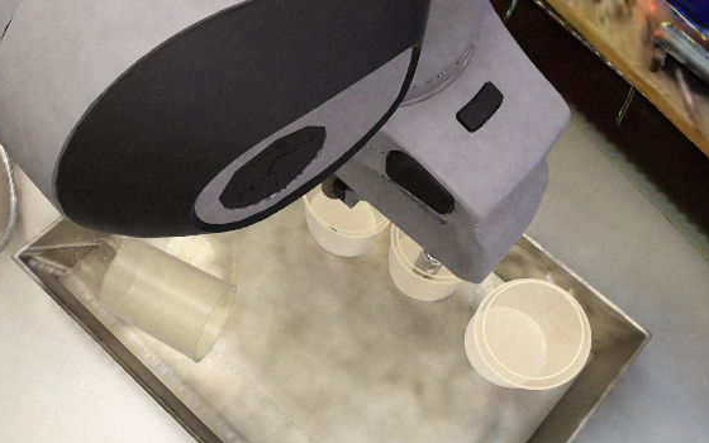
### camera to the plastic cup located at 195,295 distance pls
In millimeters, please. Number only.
476

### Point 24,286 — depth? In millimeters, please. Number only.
520

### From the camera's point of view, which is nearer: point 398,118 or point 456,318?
point 398,118

